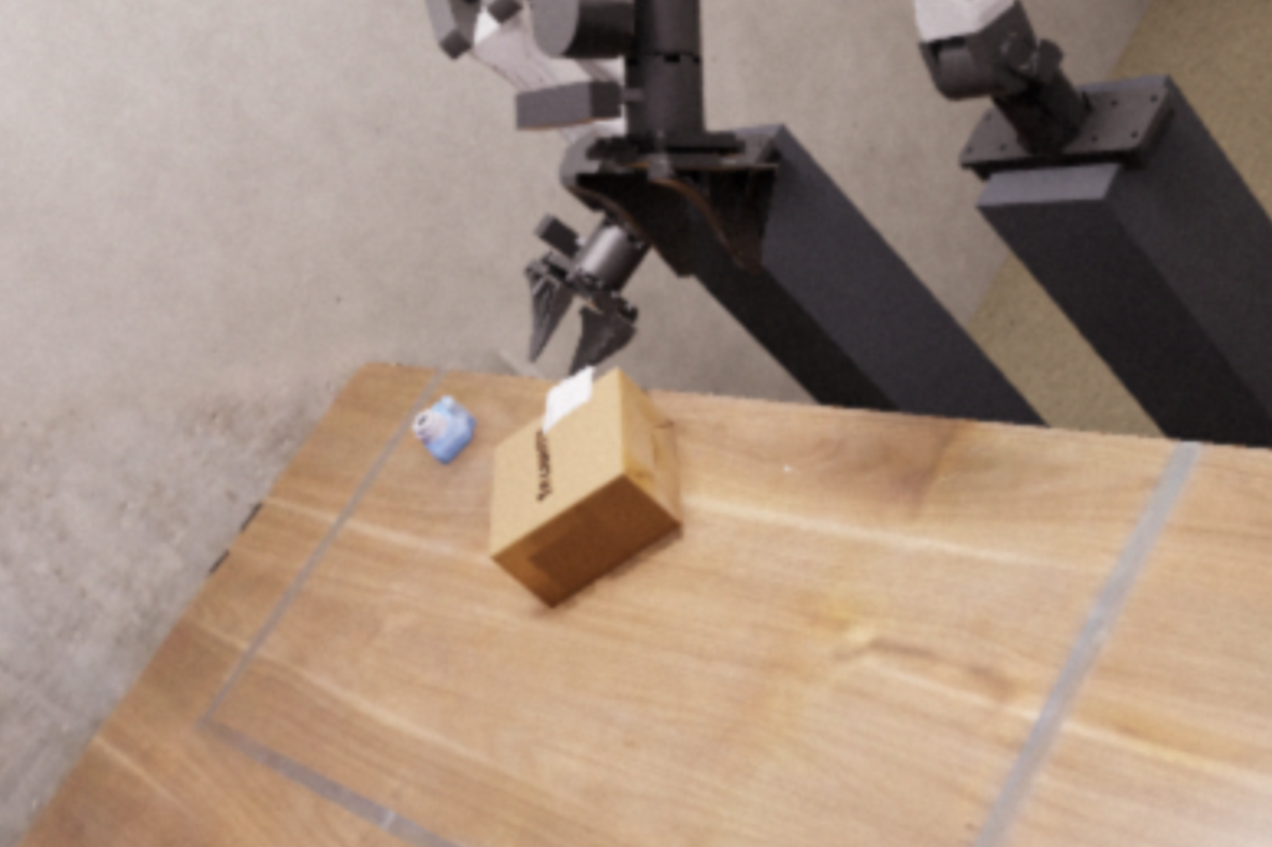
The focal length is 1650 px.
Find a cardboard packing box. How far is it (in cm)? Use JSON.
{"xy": [606, 505], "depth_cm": 142.6}
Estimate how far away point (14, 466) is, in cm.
191.6
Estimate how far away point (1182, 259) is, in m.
1.425
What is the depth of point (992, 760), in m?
1.062
